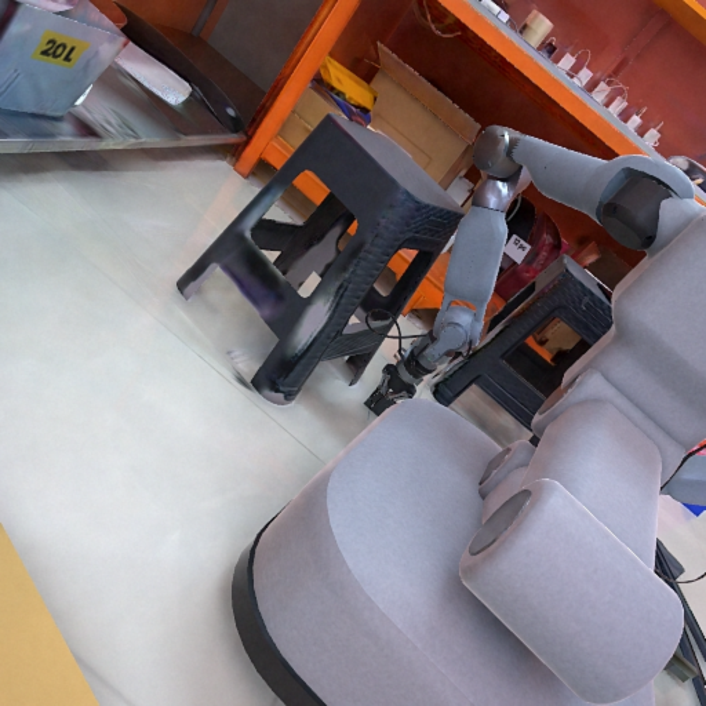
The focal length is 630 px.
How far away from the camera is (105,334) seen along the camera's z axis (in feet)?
3.715

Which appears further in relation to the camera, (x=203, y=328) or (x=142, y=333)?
(x=203, y=328)

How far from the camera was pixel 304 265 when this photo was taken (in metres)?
1.661

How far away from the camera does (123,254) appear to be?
4.455 feet

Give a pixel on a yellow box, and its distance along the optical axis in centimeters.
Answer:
(328, 69), 208.9 centimeters

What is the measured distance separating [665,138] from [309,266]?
61.57 inches

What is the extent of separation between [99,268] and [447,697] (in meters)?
1.004

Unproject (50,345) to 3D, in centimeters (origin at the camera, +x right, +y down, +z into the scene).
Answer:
(-49.2, -1.2, 102.8)

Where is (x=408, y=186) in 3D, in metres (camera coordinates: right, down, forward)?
(0.105, -0.312, 1.188)

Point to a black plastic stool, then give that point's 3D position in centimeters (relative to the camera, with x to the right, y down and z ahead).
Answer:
(382,197), at (5.5, -28.7, 116.9)

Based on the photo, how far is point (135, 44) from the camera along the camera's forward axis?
2037 millimetres

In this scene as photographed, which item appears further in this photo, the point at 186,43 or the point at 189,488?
the point at 186,43

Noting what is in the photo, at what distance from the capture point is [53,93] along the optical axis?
1.280 m

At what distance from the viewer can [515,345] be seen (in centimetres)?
172.3

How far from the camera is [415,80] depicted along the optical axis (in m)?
2.195

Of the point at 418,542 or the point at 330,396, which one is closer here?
the point at 418,542

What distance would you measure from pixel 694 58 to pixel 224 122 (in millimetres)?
1672

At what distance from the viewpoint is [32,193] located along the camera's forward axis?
131.2 cm

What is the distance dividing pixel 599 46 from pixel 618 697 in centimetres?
232.9
